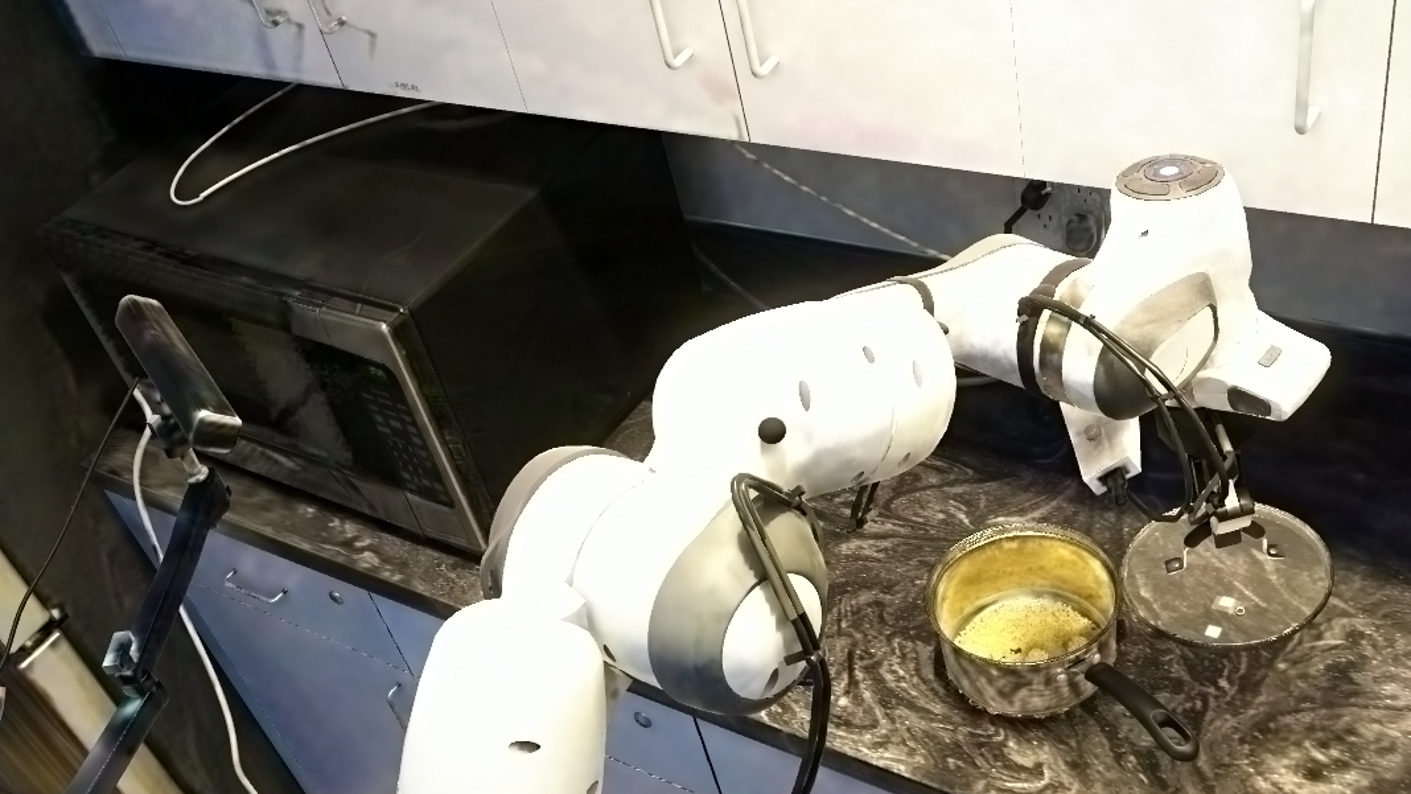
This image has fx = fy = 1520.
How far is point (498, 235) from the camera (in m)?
1.59
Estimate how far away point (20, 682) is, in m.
2.16
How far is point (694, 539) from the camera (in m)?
0.77
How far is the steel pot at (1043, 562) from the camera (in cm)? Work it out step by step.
True size ≈ 14.3 cm
Edges: (971, 699), (1116, 632)
Apparent size = √((1116 - 971)² + (699 - 632)²) = 160 px
Distance = focal length · true size / apparent size = 1520 · 14.3 / 160 = 135.8 cm
